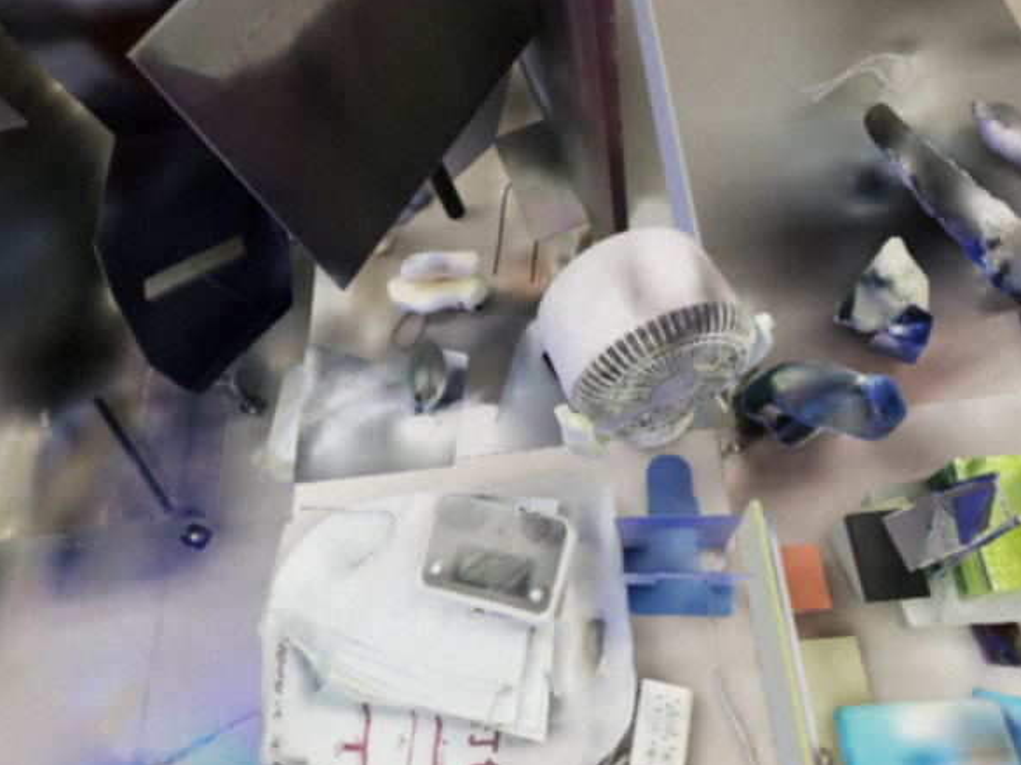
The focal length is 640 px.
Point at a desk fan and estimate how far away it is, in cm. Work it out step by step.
Pixel: (662, 321)
Endpoints: (554, 412), (714, 266)
Size in pixels = sqrt((714 - 554)**2 + (412 - 266)**2) = 217 px
Physical size ~ 22.2 cm
Depth = focal length * physical size / size in pixels = 640 * 22.2 / 217 = 65.5 cm
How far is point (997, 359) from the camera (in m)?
0.836
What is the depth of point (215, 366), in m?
1.386
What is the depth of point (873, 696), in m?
0.707
